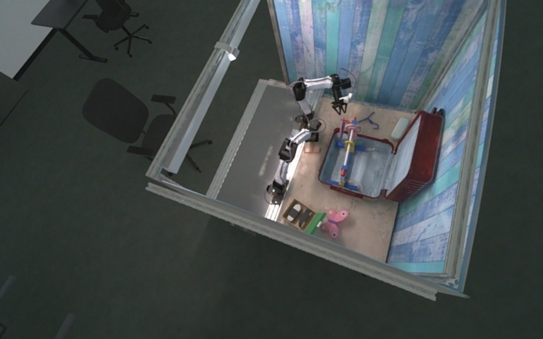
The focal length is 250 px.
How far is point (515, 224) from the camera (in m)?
2.13
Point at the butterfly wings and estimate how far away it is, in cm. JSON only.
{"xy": [331, 223], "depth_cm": 166.0}
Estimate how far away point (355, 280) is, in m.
2.21
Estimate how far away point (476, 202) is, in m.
0.75
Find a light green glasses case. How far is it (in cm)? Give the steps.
Location: (399, 134)
Endpoints: (394, 139), (406, 118)
Span in pixels = √((406 − 394)² + (139 − 118)²) = 24 px
Physical span ≈ 17.9 cm
Depth = focal length × physical span ÷ span in pixels = 250 × 17.9 ÷ 24 = 186.5 cm
